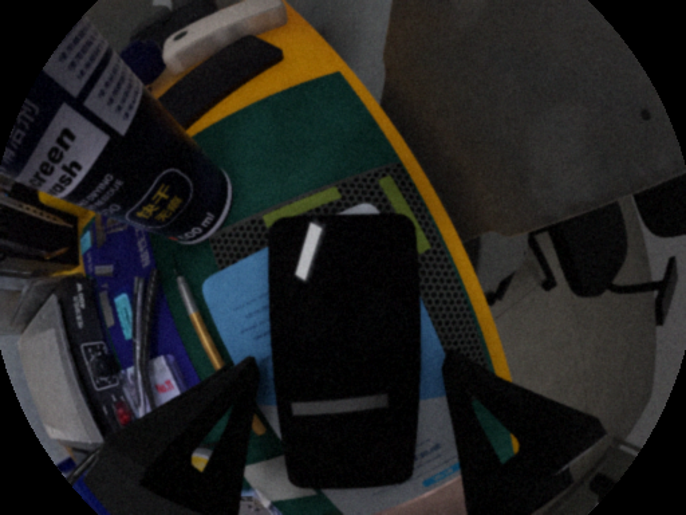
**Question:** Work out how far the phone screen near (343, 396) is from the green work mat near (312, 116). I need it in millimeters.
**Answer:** 191 millimeters

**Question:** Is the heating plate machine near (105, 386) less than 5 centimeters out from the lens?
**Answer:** No

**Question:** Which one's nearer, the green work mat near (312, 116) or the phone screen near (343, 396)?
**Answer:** The phone screen

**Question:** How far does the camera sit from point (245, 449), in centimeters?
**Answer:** 7.6 centimeters

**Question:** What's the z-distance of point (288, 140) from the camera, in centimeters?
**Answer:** 16.6 centimeters

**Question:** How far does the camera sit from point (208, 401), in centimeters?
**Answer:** 6.0 centimeters

